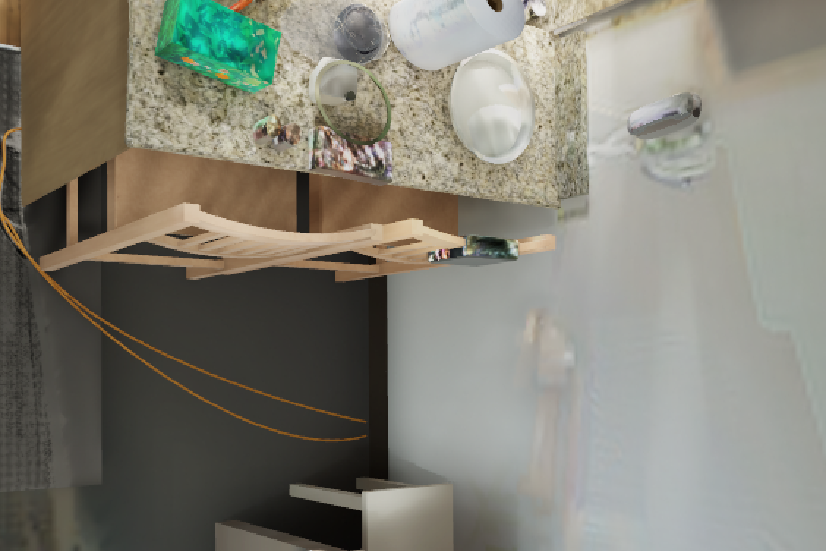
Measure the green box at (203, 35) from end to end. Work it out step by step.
Actual size ≈ 23.7 cm
Edge pixels: (161, 18), (275, 64)
Apparent size = √((275 − 161)² + (64 − 18)²) = 123 px
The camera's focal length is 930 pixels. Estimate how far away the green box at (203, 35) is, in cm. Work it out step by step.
Depth = focal length × actual size / apparent size = 930 × 23.7 / 123 = 179.2 cm
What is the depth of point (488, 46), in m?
2.133
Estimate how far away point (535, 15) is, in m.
2.539
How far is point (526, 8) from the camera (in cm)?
253.9
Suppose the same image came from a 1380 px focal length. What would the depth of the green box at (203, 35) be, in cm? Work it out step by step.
Depth = focal length × actual size / apparent size = 1380 × 23.7 / 123 = 265.9 cm
